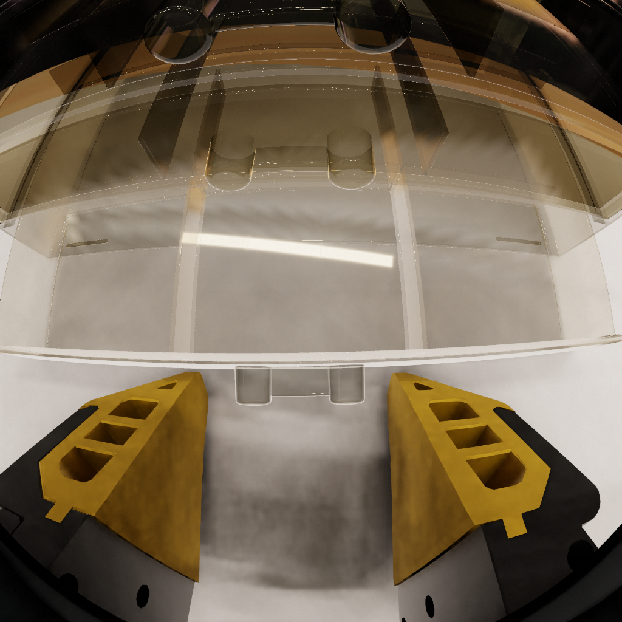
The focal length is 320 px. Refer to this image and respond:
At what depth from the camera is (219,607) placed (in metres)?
0.080

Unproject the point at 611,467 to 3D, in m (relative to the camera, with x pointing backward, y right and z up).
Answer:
(-0.089, 0.139, -0.072)

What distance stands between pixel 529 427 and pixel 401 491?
0.037 metres

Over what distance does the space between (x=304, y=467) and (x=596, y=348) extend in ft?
0.441

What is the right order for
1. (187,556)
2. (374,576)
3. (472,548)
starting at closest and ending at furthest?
(472,548)
(187,556)
(374,576)

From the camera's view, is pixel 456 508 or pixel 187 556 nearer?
pixel 456 508

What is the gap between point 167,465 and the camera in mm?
64

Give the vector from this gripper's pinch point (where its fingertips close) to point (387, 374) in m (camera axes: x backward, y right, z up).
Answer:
(-0.005, 0.030, 0.001)

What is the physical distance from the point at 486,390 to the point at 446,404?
39 mm

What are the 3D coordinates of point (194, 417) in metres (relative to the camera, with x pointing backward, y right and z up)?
(-0.086, -0.034, -0.031)

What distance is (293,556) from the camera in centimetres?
8.6

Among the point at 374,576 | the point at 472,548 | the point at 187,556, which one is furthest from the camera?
the point at 374,576

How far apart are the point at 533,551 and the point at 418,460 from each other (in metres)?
0.035

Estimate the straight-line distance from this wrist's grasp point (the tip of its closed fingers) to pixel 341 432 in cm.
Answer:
2.2

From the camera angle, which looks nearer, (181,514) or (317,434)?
(181,514)

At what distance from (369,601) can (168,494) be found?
0.278 feet

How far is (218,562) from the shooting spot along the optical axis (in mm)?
85

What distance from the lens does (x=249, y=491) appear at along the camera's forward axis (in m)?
0.093

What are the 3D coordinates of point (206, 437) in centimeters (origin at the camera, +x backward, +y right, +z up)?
(-9.7, -3.4, -4.2)

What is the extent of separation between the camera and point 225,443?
96 millimetres

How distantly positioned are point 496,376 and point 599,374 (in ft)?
0.200

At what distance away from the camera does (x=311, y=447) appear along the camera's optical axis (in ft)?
0.316

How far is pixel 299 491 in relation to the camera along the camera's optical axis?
0.304 feet

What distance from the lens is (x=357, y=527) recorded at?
0.293 ft

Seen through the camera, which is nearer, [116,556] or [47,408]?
[116,556]

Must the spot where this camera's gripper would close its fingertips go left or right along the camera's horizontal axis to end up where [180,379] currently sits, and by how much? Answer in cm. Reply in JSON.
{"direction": "left", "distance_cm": 3.3}
